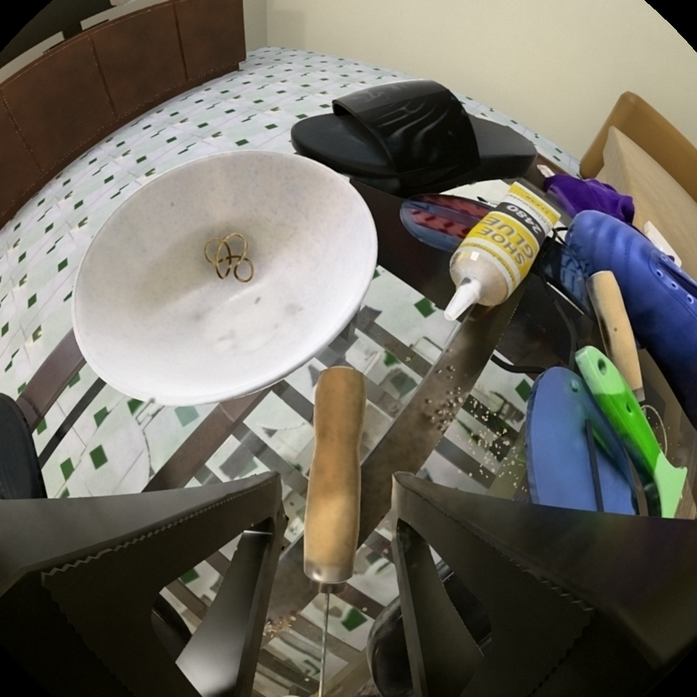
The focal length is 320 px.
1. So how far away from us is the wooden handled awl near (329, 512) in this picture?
105 mm.
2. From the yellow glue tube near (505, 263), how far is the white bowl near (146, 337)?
172 mm.
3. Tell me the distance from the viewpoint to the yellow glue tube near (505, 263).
139 mm.
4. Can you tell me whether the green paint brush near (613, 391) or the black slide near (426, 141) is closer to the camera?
The green paint brush.
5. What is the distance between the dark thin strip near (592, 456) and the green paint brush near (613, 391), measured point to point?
38 mm.
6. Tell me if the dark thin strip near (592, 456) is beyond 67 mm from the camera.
Yes.
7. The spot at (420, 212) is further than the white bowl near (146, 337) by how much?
72 mm.
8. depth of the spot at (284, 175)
129 mm.
